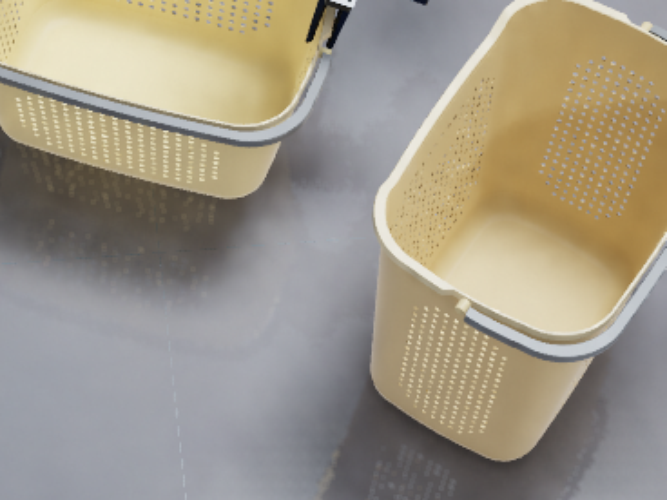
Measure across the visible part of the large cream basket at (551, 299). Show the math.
Real span ≈ 42.4 cm
Edges: (401, 409), (658, 27)
Span in pixels = √((658 - 401)² + (409 - 27)²) = 460 px
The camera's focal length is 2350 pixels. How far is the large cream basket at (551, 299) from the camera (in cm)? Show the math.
Depth = focal length · real span / span in pixels = 2350 · 42.4 / 460 = 216.6 cm
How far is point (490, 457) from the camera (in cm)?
220.7
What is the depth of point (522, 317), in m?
2.299
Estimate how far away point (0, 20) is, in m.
2.293
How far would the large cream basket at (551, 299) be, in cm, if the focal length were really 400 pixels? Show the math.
Depth = focal length · real span / span in pixels = 400 · 42.4 / 460 = 36.9 cm
